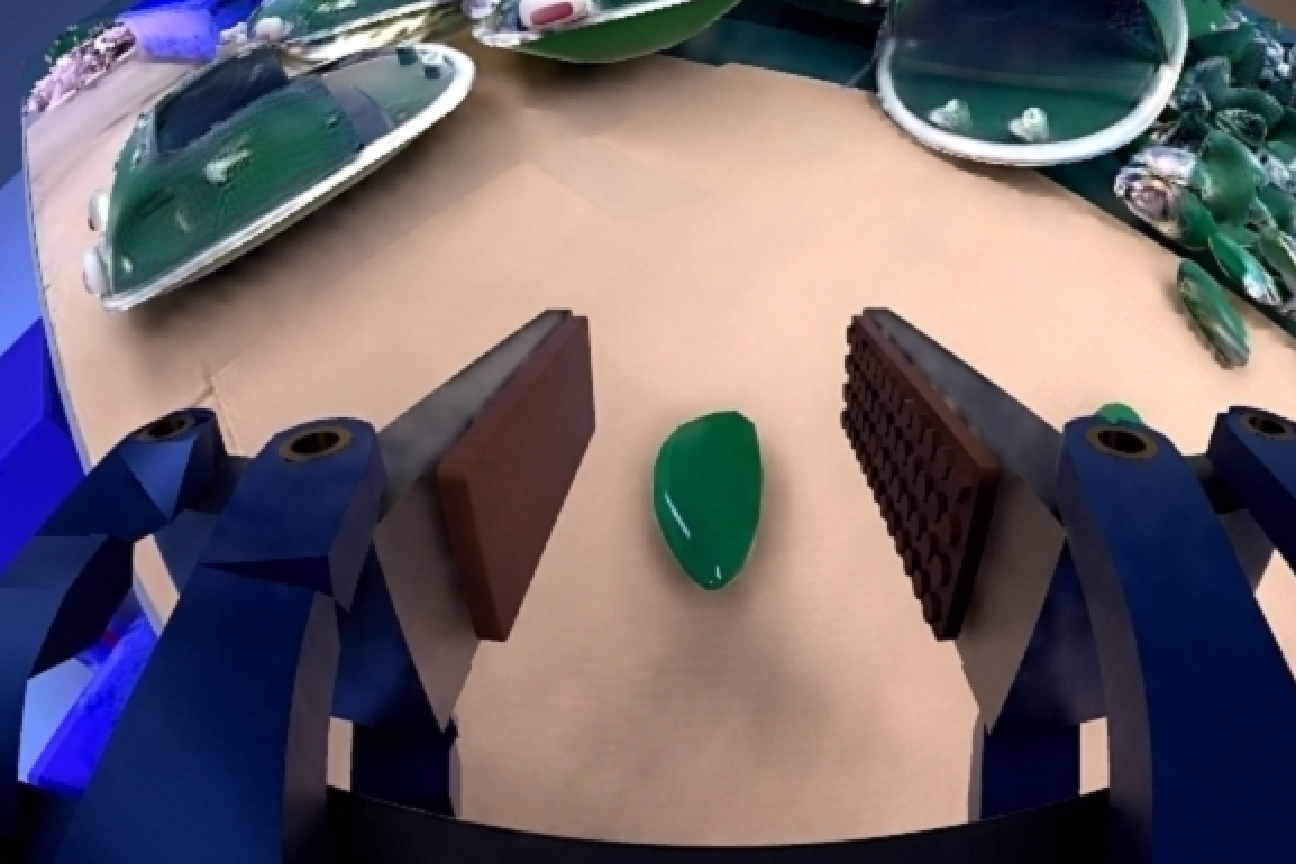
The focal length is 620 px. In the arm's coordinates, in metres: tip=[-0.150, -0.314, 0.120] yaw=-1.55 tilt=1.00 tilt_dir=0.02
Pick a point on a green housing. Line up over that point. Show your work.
Green housing: at (971, 12)
Going straight down, the gripper lands at: (716, 459)
Offset right in the image ≈ 0.121 m
Offset up in the image ≈ 0.215 m
Image right, in the arm's axes = (cos(yaw), sin(yaw)) = (cos(-1.55), sin(-1.55)) = (0.021, -1.000)
Image up, in the arm's axes = (-sin(yaw), cos(yaw)) = (1.000, 0.021)
Move = offset right × image right + offset up × image up = 0.121 × (0.021, -1.000) + 0.215 × (1.000, 0.021) = (0.218, -0.116) m
Target = tip + move = (-0.150, -0.314) + (0.218, -0.116) = (0.068, -0.430) m
Distance to move = √(0.218² + (-0.116)²) = 0.247 m
Lined up before the move (within 0.02 m)? 0.247 ≥ 0.02, so no
